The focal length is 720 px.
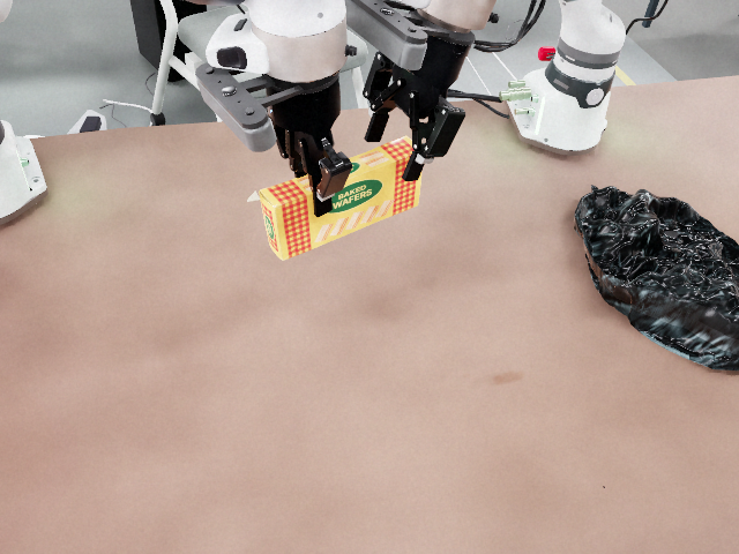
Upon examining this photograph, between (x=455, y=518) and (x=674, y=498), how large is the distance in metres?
0.282

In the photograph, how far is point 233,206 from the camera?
1.224m

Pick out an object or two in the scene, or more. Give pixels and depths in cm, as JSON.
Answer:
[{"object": "black bag", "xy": [715, 308], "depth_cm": 100.9}]

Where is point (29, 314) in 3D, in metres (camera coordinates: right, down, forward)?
(-0.486, 0.054, 1.033)

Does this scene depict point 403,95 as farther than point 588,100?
No

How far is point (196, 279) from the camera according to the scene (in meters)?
1.099

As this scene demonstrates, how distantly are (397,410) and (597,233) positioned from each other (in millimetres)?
487

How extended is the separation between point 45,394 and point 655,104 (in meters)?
1.314

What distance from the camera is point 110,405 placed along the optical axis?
935mm

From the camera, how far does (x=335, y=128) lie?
1403mm

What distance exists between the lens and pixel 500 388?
0.991 metres

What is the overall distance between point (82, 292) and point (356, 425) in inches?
18.13

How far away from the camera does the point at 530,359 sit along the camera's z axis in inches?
40.55

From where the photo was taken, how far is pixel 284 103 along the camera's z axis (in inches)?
27.42

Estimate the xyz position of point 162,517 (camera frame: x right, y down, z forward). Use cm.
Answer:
(-24.0, 27.9, 83.5)

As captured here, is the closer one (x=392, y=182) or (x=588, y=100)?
(x=392, y=182)

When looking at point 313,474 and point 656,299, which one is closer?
point 313,474

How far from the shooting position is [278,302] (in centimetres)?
107.7
